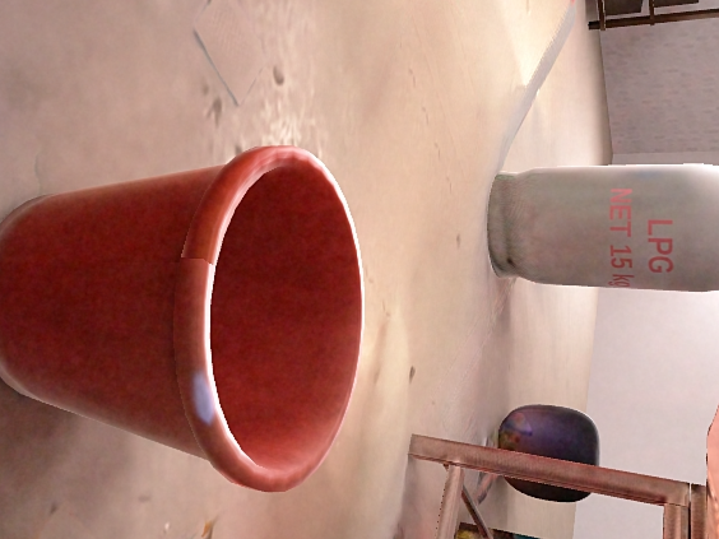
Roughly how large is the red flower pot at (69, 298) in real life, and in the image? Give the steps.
Physical span: about 28.2 cm
Opposite edges: (14, 209), (361, 355)
Span in pixels = sqrt((361 - 14)^2 + (355 - 209)^2) = 376 px
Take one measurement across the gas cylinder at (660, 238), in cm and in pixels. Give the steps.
Physical span: about 28.6 cm
Opposite edges: (660, 164), (660, 290)
Span in pixels = 290 - 164 = 126 px
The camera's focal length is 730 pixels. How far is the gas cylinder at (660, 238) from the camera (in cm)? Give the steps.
Depth = focal length * physical span / span in pixels = 730 * 28.6 / 126 = 165.7 cm
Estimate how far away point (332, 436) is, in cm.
54.9
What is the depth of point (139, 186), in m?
0.497
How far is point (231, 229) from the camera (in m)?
0.600
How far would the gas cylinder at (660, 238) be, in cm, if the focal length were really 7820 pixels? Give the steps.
Depth = focal length * physical span / span in pixels = 7820 * 28.6 / 126 = 1775.0 cm
